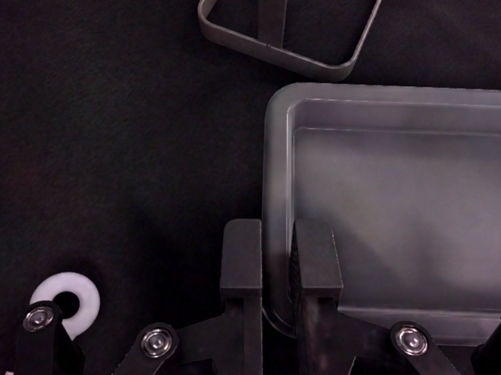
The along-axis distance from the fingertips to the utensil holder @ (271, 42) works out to 0.08 m.
